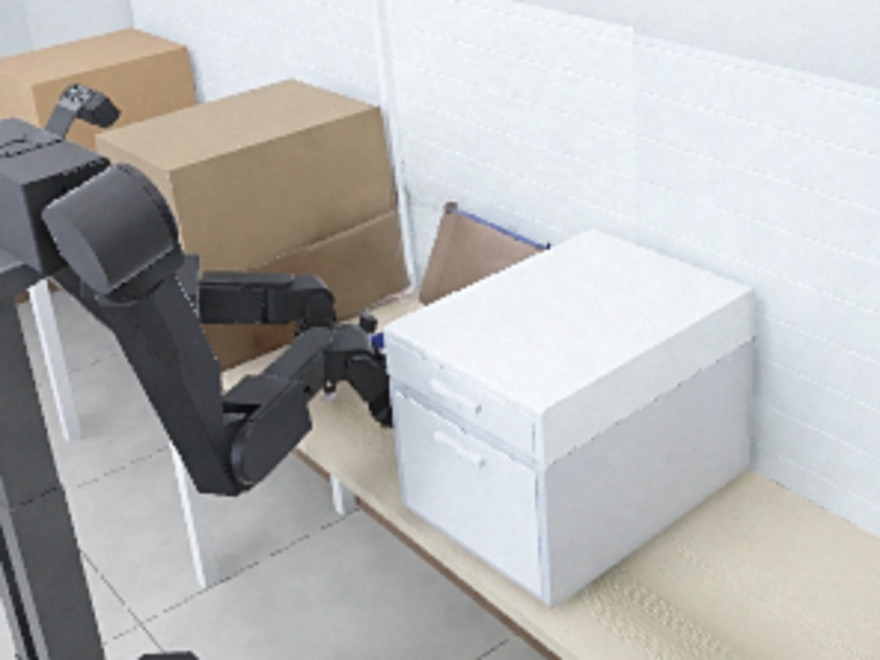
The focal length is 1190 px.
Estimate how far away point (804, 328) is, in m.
1.674
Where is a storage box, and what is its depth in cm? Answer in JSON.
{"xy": [539, 382], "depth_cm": 151.9}
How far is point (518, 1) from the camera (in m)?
1.946
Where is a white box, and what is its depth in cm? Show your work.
Pixel: (652, 486)
Edge pixels: (402, 500), (748, 463)
Size in the image = sqrt((748 - 402)**2 + (500 - 463)**2) = 348 px
Physical size ~ 53.0 cm
Distance from the camera = focal length * physical size / size in the image = 1190 * 53.0 / 348 = 181.2 cm
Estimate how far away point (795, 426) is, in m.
1.746
